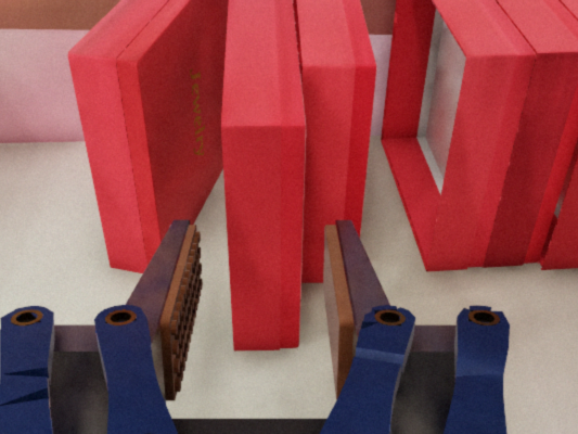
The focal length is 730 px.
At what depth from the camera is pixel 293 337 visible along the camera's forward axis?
24.2 centimetres

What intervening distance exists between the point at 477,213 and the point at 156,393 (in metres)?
0.169

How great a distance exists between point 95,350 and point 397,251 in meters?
0.167

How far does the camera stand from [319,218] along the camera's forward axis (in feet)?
0.821

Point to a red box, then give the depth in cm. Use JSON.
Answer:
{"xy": [267, 51], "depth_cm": 21.9}

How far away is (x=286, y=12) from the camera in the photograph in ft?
0.794

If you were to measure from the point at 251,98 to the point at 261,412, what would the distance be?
0.320ft

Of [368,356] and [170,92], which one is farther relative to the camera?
[170,92]

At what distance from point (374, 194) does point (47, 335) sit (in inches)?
7.80

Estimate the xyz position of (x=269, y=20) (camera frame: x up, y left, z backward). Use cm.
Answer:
(6.4, 0.6, -23.6)

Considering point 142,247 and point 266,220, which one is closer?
point 266,220

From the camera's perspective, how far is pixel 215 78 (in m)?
0.291

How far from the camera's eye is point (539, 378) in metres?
0.239

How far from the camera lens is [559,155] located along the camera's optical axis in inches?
9.72

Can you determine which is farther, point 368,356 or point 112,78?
point 112,78

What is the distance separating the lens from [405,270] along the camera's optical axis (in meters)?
0.277

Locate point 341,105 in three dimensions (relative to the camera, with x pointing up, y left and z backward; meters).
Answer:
(0.034, -0.016, -0.222)

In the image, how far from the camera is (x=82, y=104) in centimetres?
22.8
